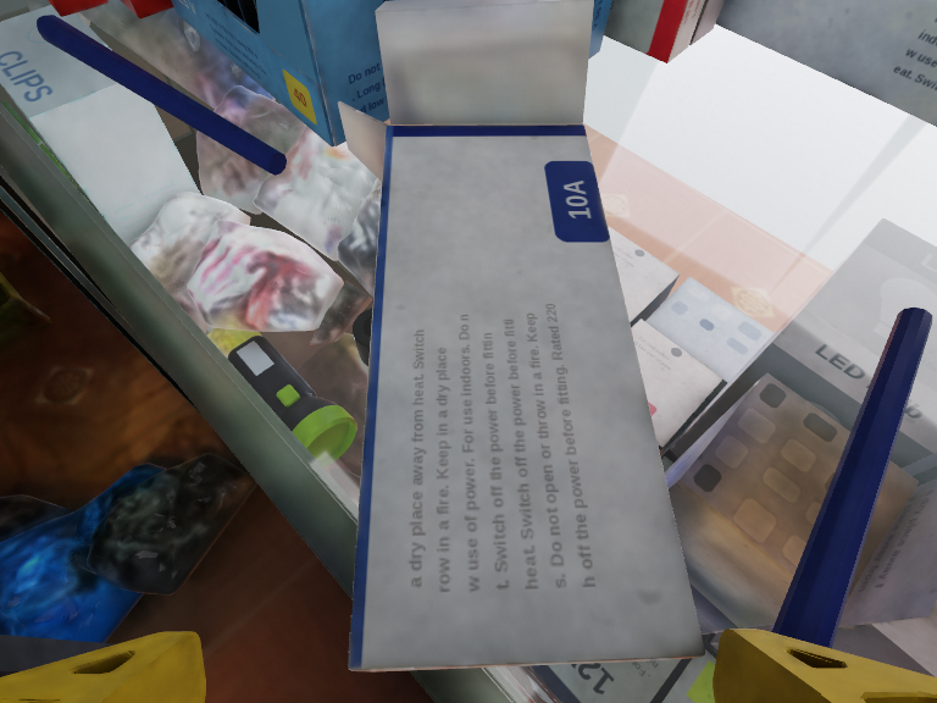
[request] How far sideways must you move the gripper to be aligned with the dark blue rod seen at 852,480 (centimeters)? Roughly is fine. Leave out the unit. Use signs: + is right.
[reply] 9
[request] What left-right shift would put the TCP in line with the spot at 205,25 (centimeters)? Roughly is fine. Leave out the unit. Positive means right.
[reply] -10
[request] lateral/vertical alignment correction for the spot at 447,56
I need it in centimeters. Roughly is fine. Leave out the unit. Use signs: + is right and up.
[reply] [0, 11]
[request] What's the horizontal offset of the spot at 66,221 from the tool tip in this view (centimeters)? Roughly is fine. Leave out the unit. Count right as positive.
[reply] -13
[request] Camera-to-spot at 66,221 range (centimeters)? Roughly is fine. Leave out the unit.
[reply] 17
[request] Fingertips to the narrow white open box seen at 525,455, what's the distance (centimeters)? Roughly is fine. Leave out the unit.
[reply] 4
[request] Teleop check — nudging the hand 20 centimeters forward, would it still be short of the spot at 447,56?
[reply] no
[request] Give me the depth of the dark blue rod seen at 852,480. I need it in centimeters. Roughly is fine. Leave out the unit.
[reply] 12
